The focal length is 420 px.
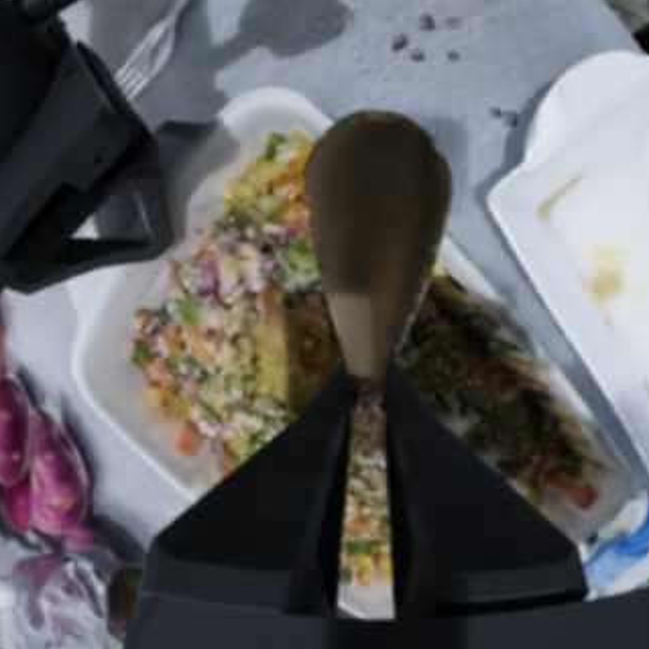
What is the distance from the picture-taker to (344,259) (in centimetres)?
5.8

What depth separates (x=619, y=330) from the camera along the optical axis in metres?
0.188

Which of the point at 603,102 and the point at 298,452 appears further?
the point at 603,102

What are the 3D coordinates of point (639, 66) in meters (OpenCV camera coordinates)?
(0.122, -0.111, 0.115)

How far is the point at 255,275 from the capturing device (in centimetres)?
19.7

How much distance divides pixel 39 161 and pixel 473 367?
195 mm

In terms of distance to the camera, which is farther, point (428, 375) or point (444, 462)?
point (428, 375)

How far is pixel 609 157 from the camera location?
0.529 feet

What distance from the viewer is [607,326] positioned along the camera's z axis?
183 millimetres

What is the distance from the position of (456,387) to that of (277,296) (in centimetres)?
9.7

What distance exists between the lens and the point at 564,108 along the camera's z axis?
0.129 m

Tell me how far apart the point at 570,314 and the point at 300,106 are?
0.140 metres

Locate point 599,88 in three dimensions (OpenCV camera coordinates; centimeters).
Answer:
(10.3, -9.7, 12.3)

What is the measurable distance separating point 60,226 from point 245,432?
15.3 centimetres

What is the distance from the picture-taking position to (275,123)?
0.524 feet

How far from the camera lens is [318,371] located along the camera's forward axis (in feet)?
0.677

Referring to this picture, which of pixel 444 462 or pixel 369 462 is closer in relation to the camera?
pixel 444 462
